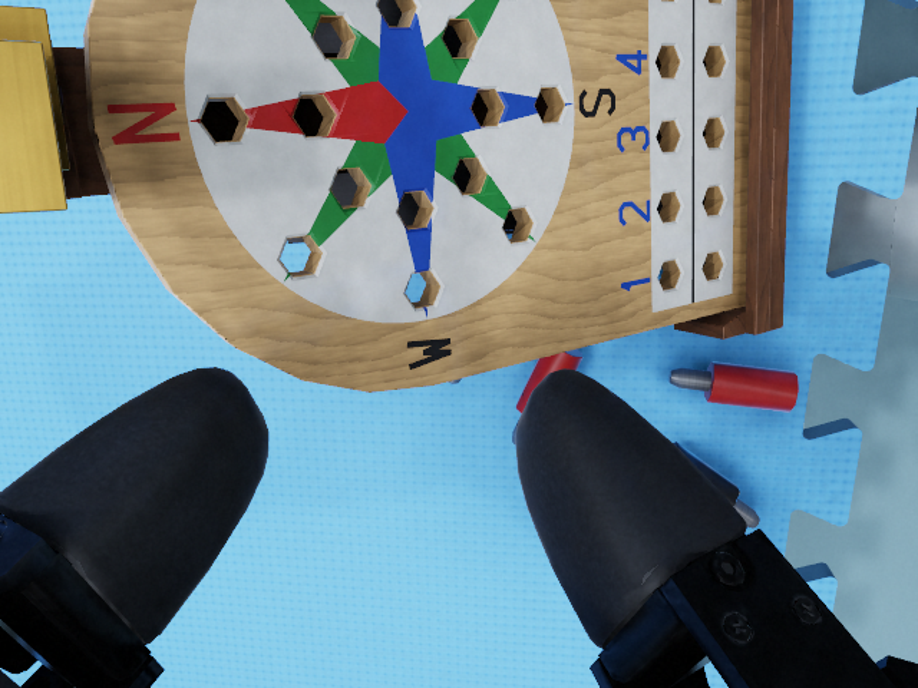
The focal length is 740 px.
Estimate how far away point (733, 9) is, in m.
0.205
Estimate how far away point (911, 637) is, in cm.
64.5
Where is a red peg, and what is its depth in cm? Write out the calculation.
Pixel: (765, 392)
Endpoints: (668, 376), (798, 392)
Span in pixels = √((798 − 668)² + (392 − 376)²) = 131 px
Real span ≈ 4.1 cm
Distance from the camera = focal length × real span ÷ span in pixels = 740 × 4.1 ÷ 131 = 23.2 cm
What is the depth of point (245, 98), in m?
0.142
